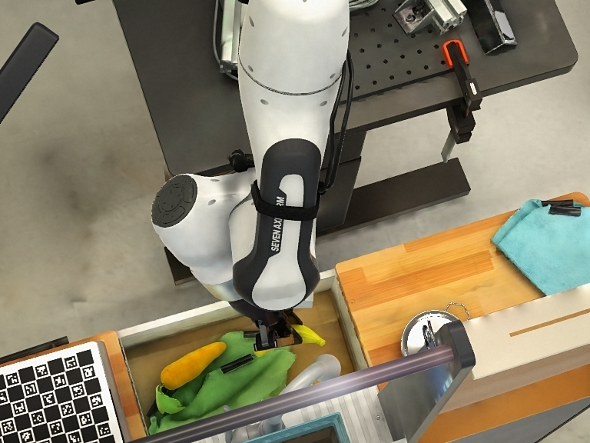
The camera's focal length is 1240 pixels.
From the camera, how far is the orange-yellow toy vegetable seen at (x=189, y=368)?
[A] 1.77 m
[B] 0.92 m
[A]
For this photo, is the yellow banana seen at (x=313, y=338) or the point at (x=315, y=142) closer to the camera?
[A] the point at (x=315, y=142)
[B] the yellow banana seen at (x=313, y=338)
[A]
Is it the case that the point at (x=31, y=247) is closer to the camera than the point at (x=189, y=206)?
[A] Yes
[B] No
[B]
